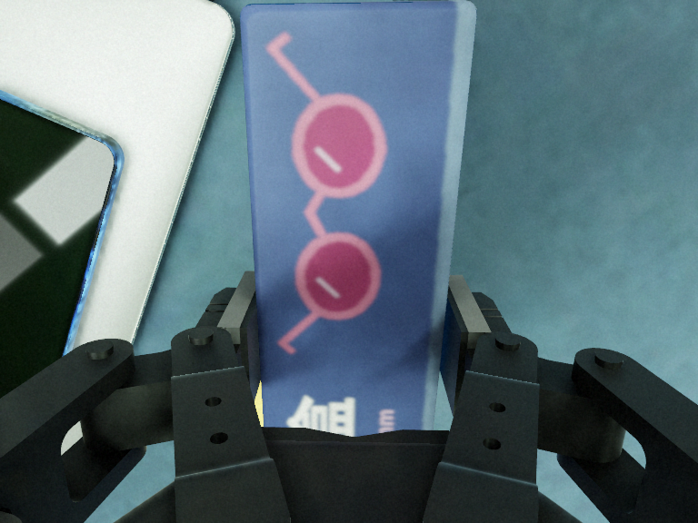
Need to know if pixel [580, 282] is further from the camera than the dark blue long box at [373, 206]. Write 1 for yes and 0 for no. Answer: 1
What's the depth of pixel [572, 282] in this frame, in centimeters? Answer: 26.8 cm.
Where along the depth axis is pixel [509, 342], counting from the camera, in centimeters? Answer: 11.1 cm.
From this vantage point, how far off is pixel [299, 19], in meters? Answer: 0.109 m.
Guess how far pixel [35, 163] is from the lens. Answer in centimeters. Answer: 23.3 cm.
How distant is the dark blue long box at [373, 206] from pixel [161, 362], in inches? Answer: 2.2 in.
